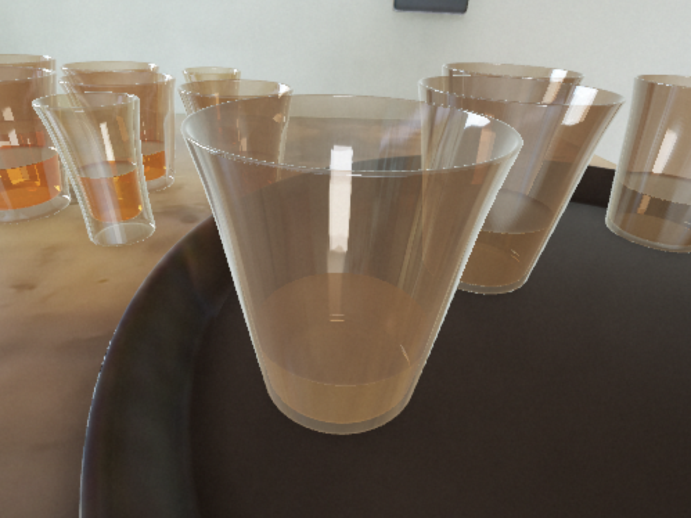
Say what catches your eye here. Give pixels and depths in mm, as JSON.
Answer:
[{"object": "shot glass", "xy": [111, 175], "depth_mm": 193}, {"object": "plain glass", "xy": [342, 189], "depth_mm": 66}]

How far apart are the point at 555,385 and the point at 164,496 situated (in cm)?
12.4

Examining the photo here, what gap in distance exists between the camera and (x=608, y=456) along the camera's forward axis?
11.7 centimetres

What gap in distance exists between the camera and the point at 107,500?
7.9 cm

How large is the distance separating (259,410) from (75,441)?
5.3 centimetres

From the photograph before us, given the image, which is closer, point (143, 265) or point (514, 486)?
point (514, 486)

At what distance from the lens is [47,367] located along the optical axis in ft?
0.457

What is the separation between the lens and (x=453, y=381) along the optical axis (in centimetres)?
13.8

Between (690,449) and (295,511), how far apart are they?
4.56 inches

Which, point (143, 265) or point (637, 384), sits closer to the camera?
point (637, 384)

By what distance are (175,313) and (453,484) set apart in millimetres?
106

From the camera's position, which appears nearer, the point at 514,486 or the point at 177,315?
the point at 514,486

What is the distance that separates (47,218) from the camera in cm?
23.8

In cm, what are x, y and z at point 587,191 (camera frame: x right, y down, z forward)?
(17.1, -4.7, 28.7)

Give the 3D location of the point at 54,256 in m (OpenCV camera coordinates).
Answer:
(-0.146, -0.001, 0.201)

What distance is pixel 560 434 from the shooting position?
4.81 inches

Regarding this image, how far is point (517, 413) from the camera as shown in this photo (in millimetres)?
128

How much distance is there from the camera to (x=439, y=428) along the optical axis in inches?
4.80
